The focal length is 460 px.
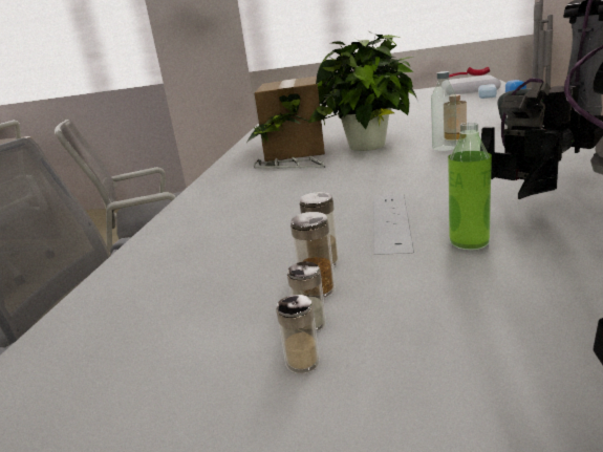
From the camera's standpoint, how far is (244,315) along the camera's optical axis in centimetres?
69.4

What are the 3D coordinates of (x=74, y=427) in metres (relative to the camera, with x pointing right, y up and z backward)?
(-0.261, -0.231, -0.521)

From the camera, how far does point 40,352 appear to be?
2.169ft

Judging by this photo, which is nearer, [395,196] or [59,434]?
[59,434]

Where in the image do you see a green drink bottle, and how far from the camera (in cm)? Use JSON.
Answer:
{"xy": [476, 158], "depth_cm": 73.5}

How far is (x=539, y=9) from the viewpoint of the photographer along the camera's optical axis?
2071 millimetres

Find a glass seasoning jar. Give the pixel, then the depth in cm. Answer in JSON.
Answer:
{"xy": [294, 344], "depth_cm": 54.5}

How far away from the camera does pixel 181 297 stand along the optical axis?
0.763 metres

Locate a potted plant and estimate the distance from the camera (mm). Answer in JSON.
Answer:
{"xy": [360, 102], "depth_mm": 1411}

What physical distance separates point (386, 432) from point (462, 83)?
201.2cm

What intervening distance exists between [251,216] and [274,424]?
62.2 cm

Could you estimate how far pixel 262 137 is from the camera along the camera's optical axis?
4.735 feet

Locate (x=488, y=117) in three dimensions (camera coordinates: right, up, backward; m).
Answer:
(0.666, 0.389, -1.679)

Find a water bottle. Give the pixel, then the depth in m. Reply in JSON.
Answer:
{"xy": [439, 138], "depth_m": 1.350}

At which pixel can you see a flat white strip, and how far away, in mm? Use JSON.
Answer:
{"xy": [388, 231], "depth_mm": 902}

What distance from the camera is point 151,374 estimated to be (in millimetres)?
591

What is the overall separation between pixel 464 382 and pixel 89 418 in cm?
42.9

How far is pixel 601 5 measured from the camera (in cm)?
83.6

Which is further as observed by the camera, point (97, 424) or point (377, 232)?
point (377, 232)

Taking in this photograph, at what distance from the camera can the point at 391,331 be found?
620mm

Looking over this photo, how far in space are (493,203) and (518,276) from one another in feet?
0.959

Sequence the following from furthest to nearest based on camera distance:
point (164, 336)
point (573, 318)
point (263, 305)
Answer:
1. point (263, 305)
2. point (164, 336)
3. point (573, 318)
